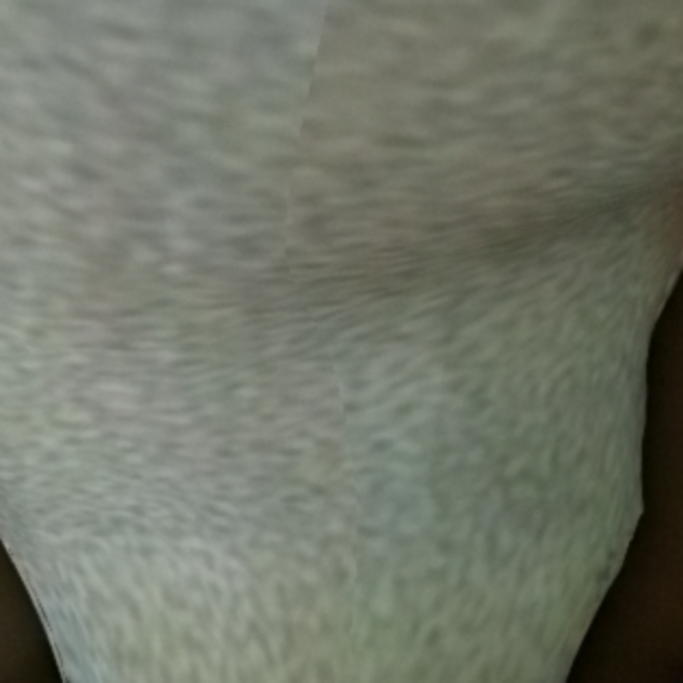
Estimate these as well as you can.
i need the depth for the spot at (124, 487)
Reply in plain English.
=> Estimated at 4.9 inches.
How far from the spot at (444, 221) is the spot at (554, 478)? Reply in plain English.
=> Around 1.3 inches, point to point.
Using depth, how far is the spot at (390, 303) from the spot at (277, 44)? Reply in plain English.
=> My estimate is 1.2 inches.
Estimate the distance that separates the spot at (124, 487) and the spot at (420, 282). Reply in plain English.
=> approx 1.4 inches
